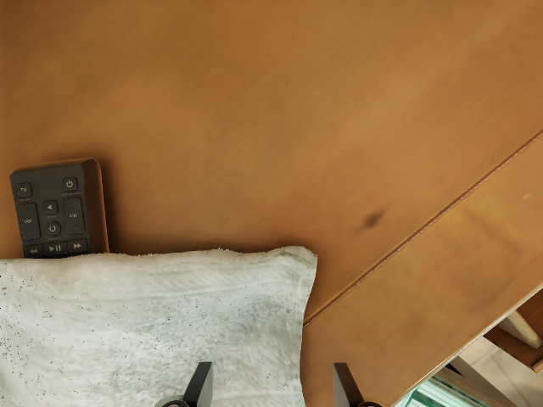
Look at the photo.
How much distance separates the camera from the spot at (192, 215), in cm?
Somewhere near 20.5 cm.

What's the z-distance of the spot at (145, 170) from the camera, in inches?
Looks like 8.0 in.

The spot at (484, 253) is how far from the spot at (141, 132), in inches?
Estimated: 9.5 in.

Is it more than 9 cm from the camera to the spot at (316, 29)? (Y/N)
Y

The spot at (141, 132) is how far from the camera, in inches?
Estimated at 8.0 in.

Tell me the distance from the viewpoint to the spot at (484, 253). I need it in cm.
Its depth is about 20.6 cm.

